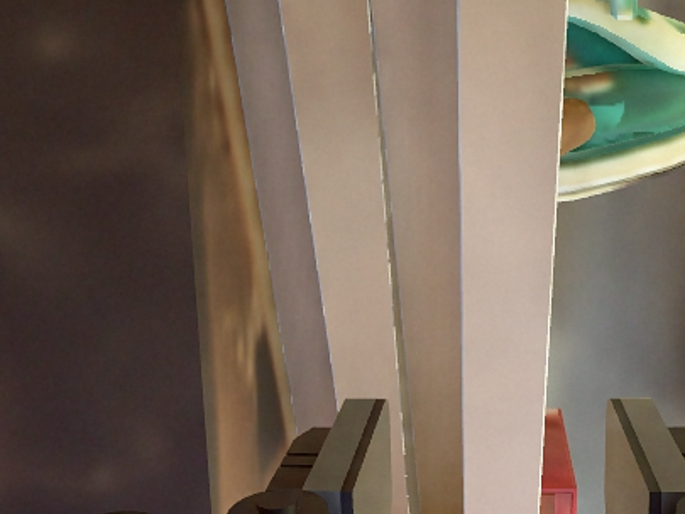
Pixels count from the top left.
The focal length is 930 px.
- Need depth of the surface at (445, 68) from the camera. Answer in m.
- 0.166 m.
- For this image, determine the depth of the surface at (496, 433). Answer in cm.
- About 17.3 cm.
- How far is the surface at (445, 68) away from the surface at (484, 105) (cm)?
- About 3.2 cm.
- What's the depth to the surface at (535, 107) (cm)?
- 13.5 cm, roughly.
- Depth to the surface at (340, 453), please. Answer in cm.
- Approximately 13.1 cm.
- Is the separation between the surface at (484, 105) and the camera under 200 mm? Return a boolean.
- true
